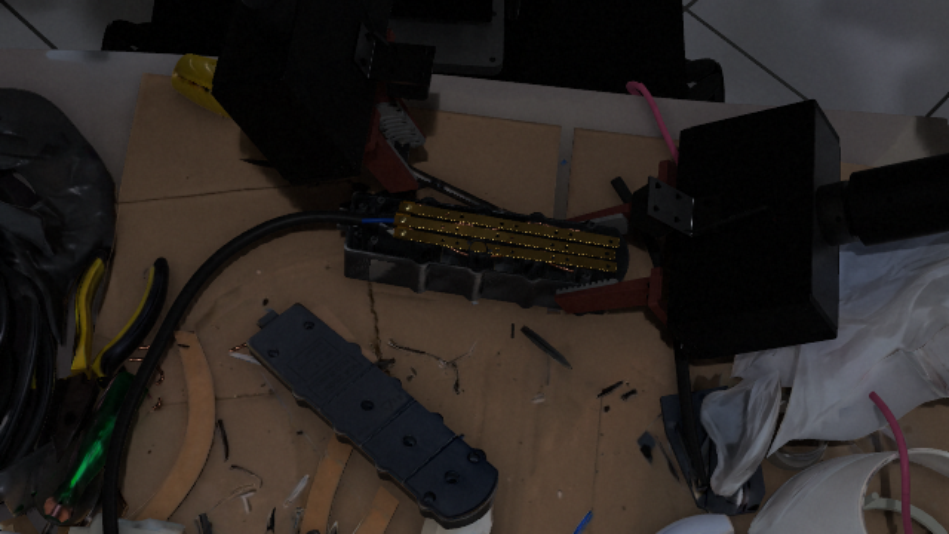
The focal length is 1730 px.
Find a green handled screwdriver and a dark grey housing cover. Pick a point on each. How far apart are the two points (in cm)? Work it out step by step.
Green handled screwdriver: at (82, 473), depth ≈ 98.6 cm
Dark grey housing cover: at (396, 423), depth ≈ 101.0 cm
Difference in the image plane ≈ 18.0 cm
Depth difference = 101.0 − 98.6 = 2.4 cm
Total distance = √(difference in the image plane² + depth difference²) = √(18.0² + 2.4²) = 18.2 cm
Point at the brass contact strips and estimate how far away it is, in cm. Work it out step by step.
Location: (583, 260)
Edges: (375, 218), (615, 258)
Size in pixels = √((615 − 375)² + (258 − 218)²) = 243 px
Real size ≈ 14.9 cm
Depth = focal length × real size / size in pixels = 1730 × 14.9 / 243 = 106.1 cm
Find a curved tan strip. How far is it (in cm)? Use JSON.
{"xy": [199, 387], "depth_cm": 103.4}
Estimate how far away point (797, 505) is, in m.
0.984
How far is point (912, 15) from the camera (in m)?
2.251
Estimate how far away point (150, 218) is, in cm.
109.6
